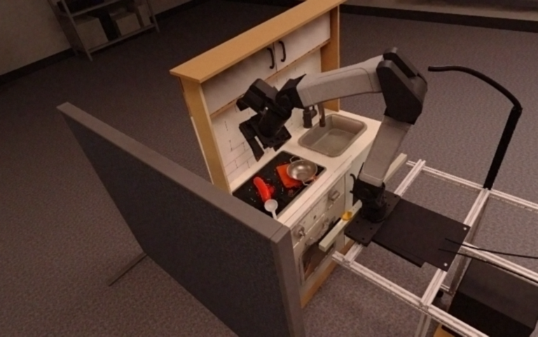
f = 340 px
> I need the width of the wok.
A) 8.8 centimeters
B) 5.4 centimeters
A
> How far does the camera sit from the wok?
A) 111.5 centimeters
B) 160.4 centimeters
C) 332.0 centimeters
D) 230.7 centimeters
A
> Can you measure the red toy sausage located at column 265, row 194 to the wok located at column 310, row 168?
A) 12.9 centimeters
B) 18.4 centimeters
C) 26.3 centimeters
B
